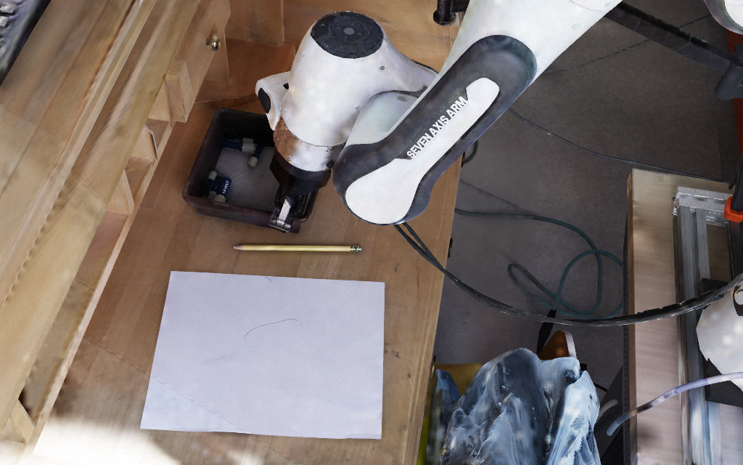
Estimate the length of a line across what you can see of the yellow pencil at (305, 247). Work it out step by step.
Actual span ≈ 17.3 cm
Opposite edges: (231, 247), (362, 248)
Span in the image = √((362 − 231)² + (248 − 247)²) = 131 px
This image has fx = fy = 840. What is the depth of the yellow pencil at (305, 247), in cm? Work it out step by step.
Distance from the camera = focal length × actual span / span in the image = 840 × 17.3 / 131 = 110.9 cm
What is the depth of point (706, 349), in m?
1.041
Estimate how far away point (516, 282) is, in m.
2.015
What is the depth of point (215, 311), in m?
1.056
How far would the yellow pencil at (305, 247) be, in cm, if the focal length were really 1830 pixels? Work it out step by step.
Distance from the camera = focal length × actual span / span in the image = 1830 × 17.3 / 131 = 241.7 cm
